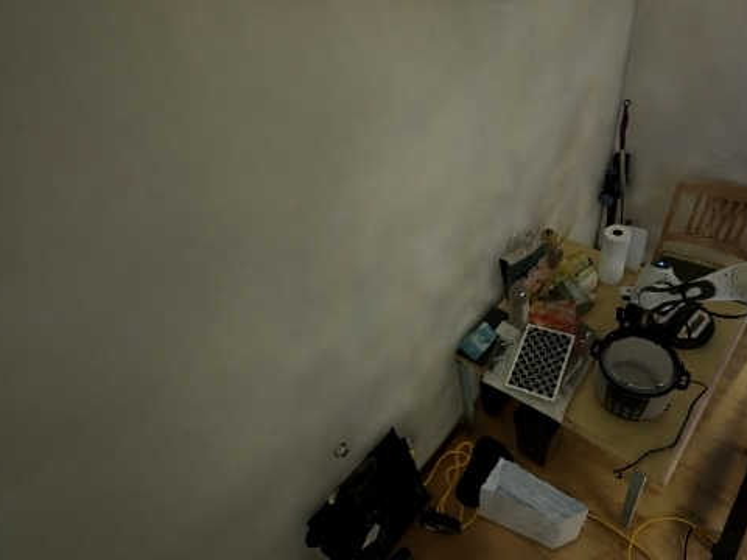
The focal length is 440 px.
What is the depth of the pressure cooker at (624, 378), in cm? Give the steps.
Physical size ~ 31.5 cm
Opposite edges: (596, 396), (673, 349)
Size in the image = sqrt((673 - 596)**2 + (396 - 349)**2) = 90 px
Depth = focal length * physical size / size in the image = 440 * 31.5 / 90 = 154.0 cm
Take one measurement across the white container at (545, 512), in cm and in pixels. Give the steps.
Physical size ~ 45.5 cm
Opposite edges: (485, 483), (580, 530)
Size in the image = sqrt((580 - 485)**2 + (530 - 483)**2) = 106 px
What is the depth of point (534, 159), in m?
1.833
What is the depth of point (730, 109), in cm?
201.1
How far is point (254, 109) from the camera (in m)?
0.858
